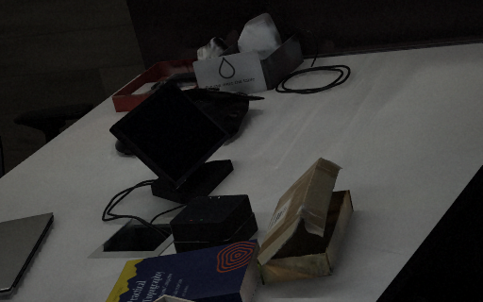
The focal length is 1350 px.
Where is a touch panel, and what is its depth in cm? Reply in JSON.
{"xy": [182, 150], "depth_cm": 270.3}
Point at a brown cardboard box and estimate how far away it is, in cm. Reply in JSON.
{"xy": [308, 236], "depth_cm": 238.5}
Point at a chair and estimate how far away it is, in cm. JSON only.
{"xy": [57, 117], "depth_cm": 365.2}
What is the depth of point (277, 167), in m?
2.753
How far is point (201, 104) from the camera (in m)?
3.106
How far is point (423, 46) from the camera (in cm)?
326.5
